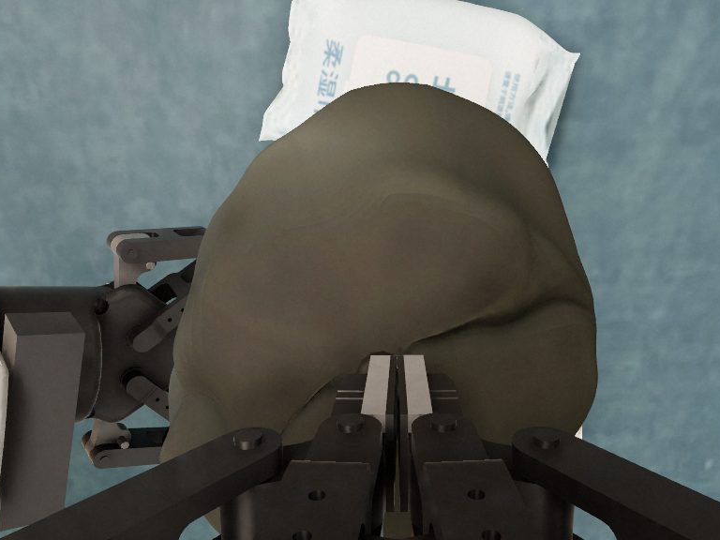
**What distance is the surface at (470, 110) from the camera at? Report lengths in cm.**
approx. 24.4 cm

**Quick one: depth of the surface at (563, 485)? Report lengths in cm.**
approx. 9.8 cm

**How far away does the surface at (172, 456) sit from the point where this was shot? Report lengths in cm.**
approx. 21.6 cm

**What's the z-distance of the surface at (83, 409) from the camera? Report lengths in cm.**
approx. 32.2 cm

